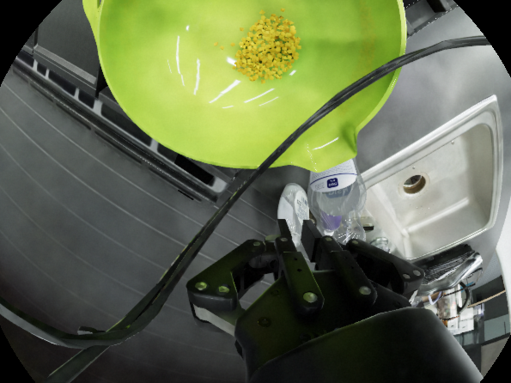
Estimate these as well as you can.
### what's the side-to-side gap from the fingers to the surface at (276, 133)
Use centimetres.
From here, 1.6 centimetres left.

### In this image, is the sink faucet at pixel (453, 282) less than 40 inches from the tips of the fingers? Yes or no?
Yes.

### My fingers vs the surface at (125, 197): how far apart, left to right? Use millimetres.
232 millimetres left, more or less.

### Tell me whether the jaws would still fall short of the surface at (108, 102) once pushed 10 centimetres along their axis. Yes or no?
No.

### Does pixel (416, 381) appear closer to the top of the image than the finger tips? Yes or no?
No.

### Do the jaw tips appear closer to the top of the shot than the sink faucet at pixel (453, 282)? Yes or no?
Yes.

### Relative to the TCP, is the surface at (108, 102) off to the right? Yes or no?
No.

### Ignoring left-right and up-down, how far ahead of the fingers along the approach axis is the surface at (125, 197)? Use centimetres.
Looks like 9.4 centimetres.

